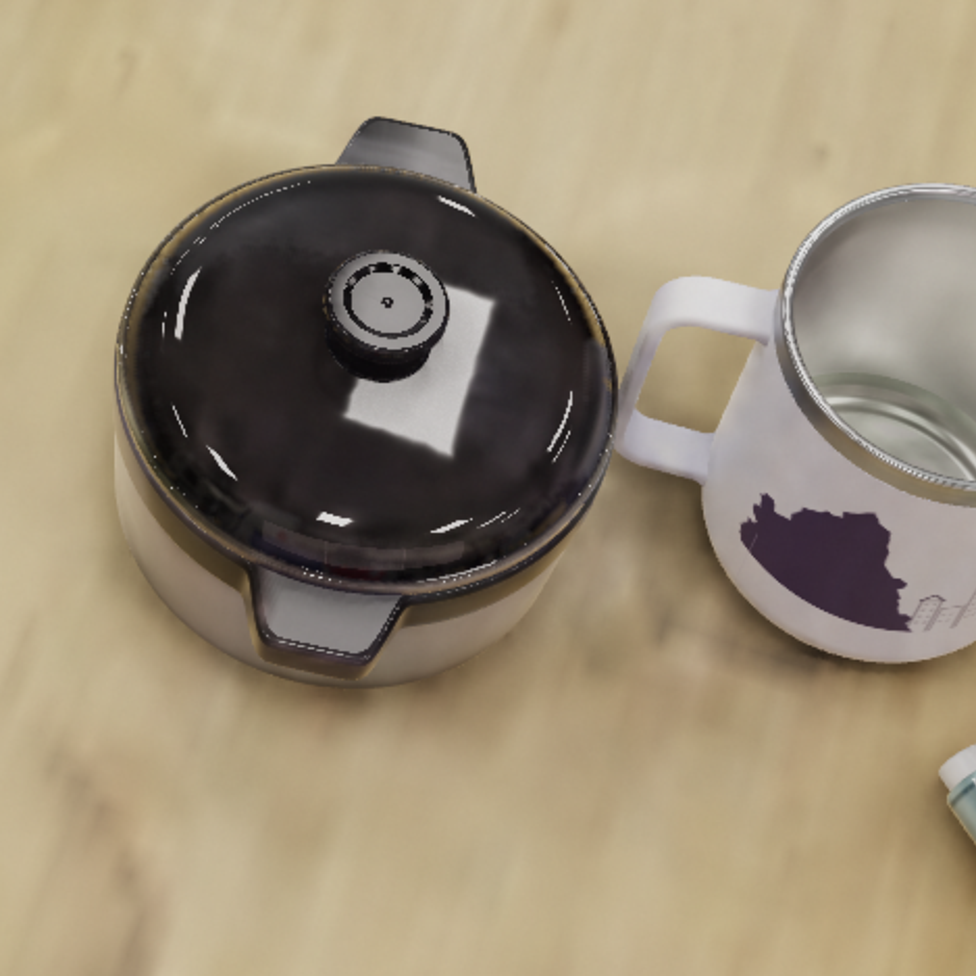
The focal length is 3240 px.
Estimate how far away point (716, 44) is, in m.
0.938
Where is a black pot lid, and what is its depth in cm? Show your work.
Location: (438, 433)
Endpoints: (116, 379), (618, 379)
Apparent span = 618 - 116 = 502 px
True span ≈ 12.3 cm
Distance from the camera = focal length · true span / apparent span = 3240 · 12.3 / 502 = 79.4 cm
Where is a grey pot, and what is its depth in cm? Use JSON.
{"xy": [419, 641], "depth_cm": 79.3}
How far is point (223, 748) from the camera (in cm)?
80.6
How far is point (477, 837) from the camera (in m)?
0.801
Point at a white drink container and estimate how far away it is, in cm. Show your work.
Location: (887, 369)
Endpoints: (814, 227), (814, 647)
Apparent span = 647 - 227 = 420 px
True span ≈ 11.0 cm
Distance from the camera = focal length · true span / apparent span = 3240 · 11.0 / 420 = 84.9 cm
